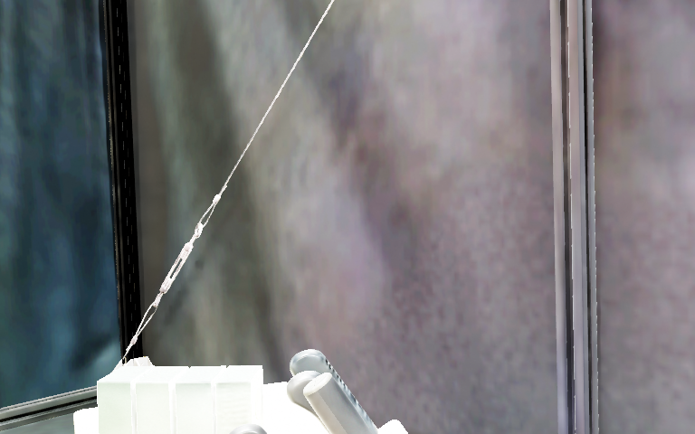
What's the z-distance of pixel (236, 419) from the camera? around 42.9 cm
Tell which is farther away: the toy sharpening steel at (329, 398) or pixel (362, 84). pixel (362, 84)
What is the depth value of pixel (33, 83)? around 85.8 cm
the depth at pixel (671, 265)? around 47.9 cm
Judging from the image, how far is pixel (58, 291) from the toy sharpening steel at (329, 398)? around 64.9 cm
Range to pixel (58, 291)? around 88.3 cm
